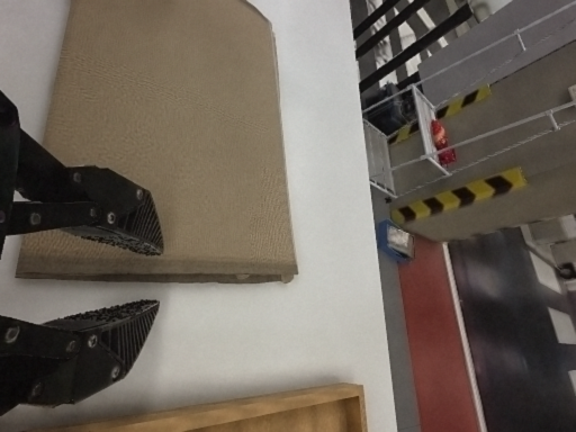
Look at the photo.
Q: Give me the depth of the blue bin at (381, 228). Reply in plain English.
A: The depth is 1988mm.
Q: The container at (407, 253) or the wooden tray at (224, 410): which one is nearer the camera? Reply in plain English.
A: The wooden tray sits closer.
Q: Give the depth of the red bag at (439, 143) relative to the camera. Reply in plain English.
A: About 1801mm from the camera.
Q: Do you think pixel (147, 39) or pixel (348, 167) is closer to the camera? Reply in plain English.
A: That would be pixel (147, 39).
Q: Does pixel (177, 426) or pixel (107, 126) sit farther from the camera? Reply in plain English.
A: Pixel (107, 126), by depth.
Q: Find the distance between pixel (218, 261) and the camera. Reply in plain English.
A: Somewhere near 238mm.
